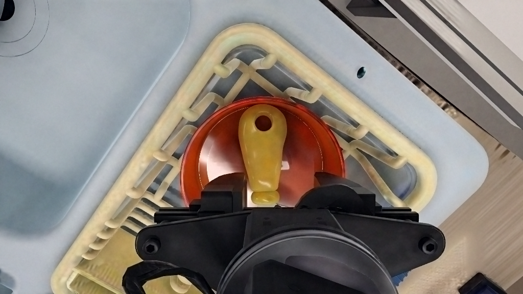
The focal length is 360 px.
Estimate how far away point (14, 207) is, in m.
0.21
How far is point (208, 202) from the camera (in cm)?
13.4
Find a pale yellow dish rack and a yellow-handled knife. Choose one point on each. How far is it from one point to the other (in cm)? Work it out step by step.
Pale yellow dish rack: pixel (73, 277), depth ≈ 19.7 cm
Yellow-handled knife: pixel (258, 163), depth ≈ 20.0 cm
Gap across the image ≈ 11.8 cm
Depth gap = 20.0 − 19.7 = 0.3 cm
Distance = √(gap across the image² + depth gap²) = √(11.8² + 0.3²) = 11.8 cm
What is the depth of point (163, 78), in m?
0.17
